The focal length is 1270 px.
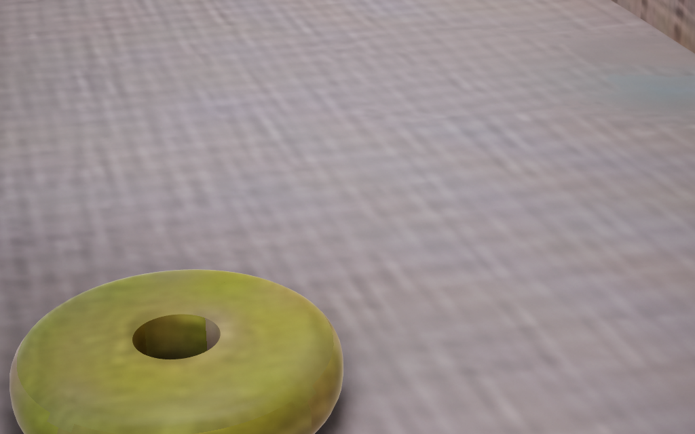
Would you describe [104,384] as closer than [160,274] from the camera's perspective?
Yes

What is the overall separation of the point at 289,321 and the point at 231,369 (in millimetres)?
21

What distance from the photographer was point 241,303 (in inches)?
10.79

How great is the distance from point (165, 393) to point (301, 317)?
38 millimetres

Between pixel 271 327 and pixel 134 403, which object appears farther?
pixel 271 327

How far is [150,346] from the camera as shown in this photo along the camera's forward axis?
0.886ft

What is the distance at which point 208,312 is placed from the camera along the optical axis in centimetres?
27.0

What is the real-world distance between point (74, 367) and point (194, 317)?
30mm

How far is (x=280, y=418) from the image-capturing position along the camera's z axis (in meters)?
0.241

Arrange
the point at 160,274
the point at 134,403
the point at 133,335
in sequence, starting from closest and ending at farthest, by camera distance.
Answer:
the point at 134,403 < the point at 133,335 < the point at 160,274

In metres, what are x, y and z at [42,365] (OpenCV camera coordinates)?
(-0.060, 0.029, 0.252)

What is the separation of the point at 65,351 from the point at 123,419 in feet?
0.091

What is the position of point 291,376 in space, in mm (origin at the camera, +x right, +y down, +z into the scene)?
(-11, 31, 248)

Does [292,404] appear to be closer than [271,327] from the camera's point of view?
Yes

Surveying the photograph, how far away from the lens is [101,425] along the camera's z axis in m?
0.236

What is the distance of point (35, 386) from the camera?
0.247 metres

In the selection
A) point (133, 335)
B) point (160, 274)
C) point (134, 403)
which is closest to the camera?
point (134, 403)

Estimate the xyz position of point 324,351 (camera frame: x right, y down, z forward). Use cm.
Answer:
(-0.5, 2.7, 25.8)

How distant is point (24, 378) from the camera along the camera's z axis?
0.821 ft

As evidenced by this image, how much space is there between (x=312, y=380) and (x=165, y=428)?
1.24 inches

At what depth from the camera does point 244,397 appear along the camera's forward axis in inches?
9.51

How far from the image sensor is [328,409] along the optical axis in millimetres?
253
